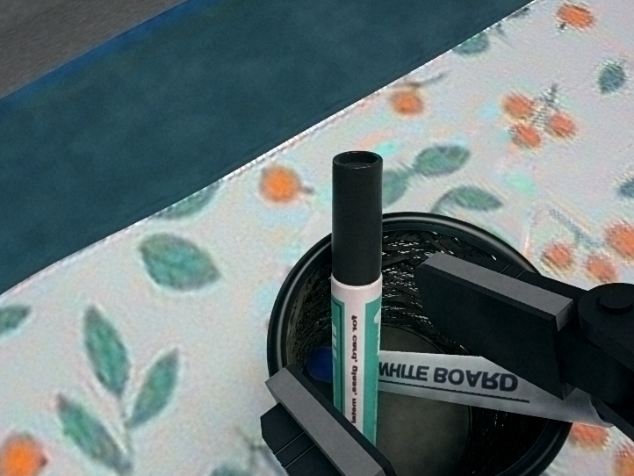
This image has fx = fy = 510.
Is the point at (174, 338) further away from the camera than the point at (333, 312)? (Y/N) Y
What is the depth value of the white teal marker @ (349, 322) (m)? 0.159
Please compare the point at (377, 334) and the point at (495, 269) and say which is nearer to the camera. point at (495, 269)
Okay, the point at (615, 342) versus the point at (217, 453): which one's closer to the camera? point at (615, 342)
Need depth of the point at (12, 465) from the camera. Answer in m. 0.214
